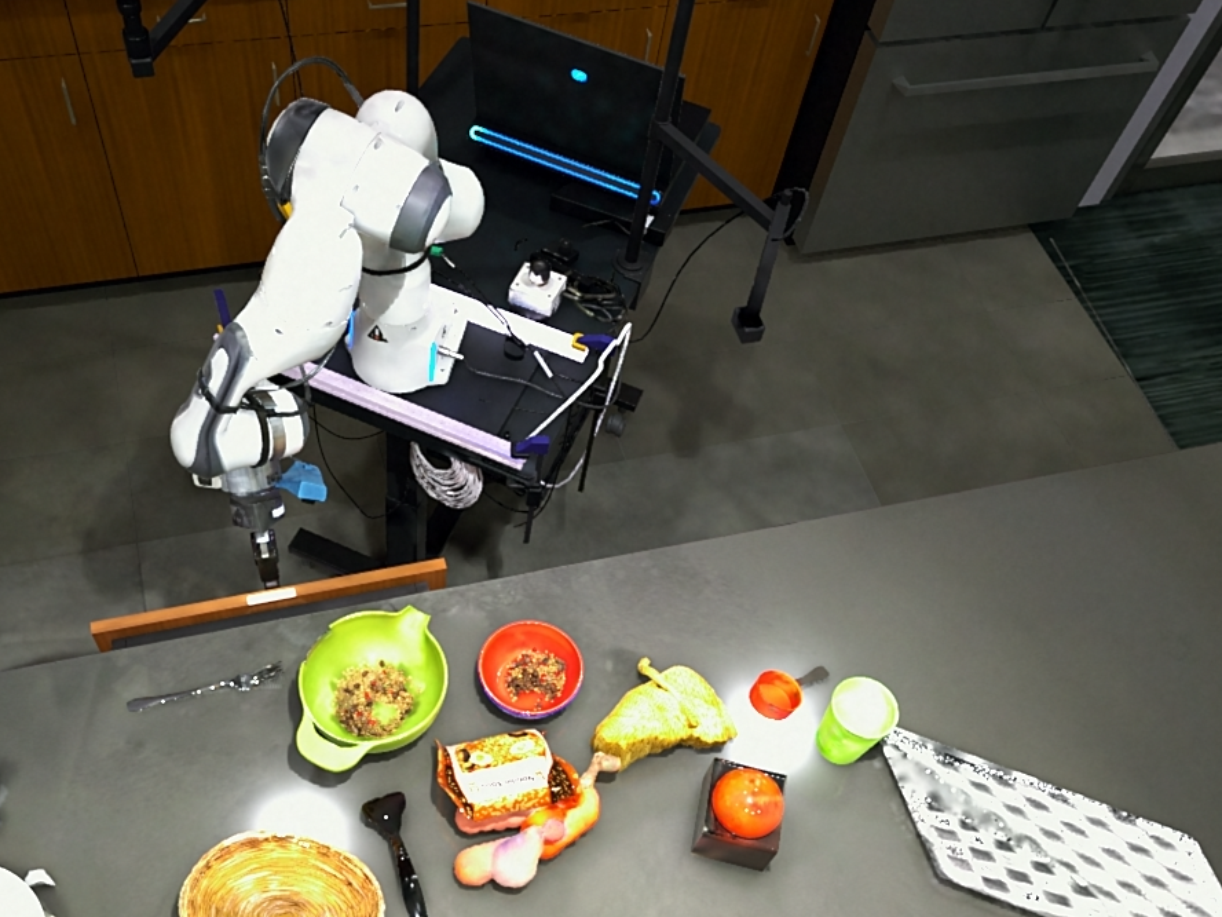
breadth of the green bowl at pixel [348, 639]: 0.19 meters.
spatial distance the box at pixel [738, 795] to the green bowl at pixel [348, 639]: 0.55 meters.
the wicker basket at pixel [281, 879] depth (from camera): 1.43 meters.
